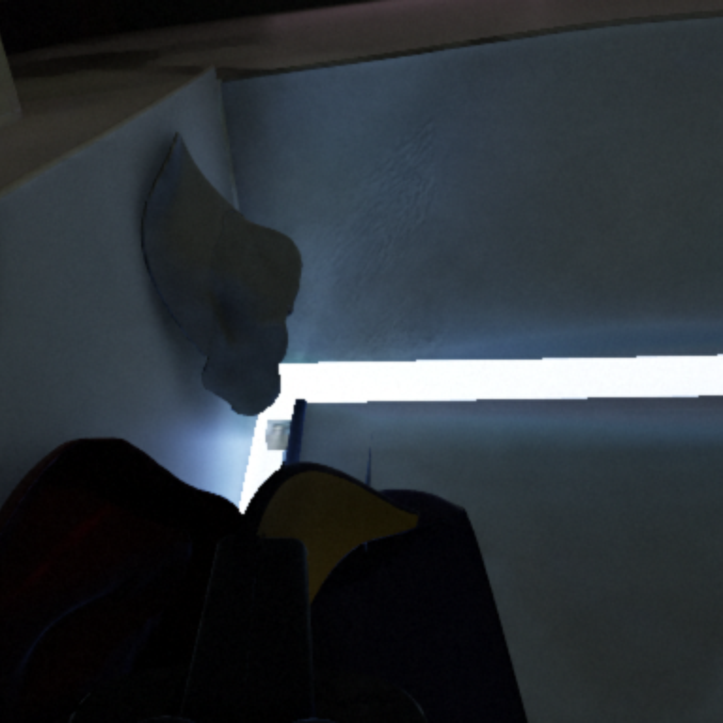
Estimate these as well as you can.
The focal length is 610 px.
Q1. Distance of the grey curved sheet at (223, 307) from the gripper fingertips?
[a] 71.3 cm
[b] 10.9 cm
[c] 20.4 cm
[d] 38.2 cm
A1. [d] 38.2 cm

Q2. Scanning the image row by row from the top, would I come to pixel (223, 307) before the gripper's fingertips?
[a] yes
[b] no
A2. [a] yes

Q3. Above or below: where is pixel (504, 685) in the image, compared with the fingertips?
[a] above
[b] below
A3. [b] below

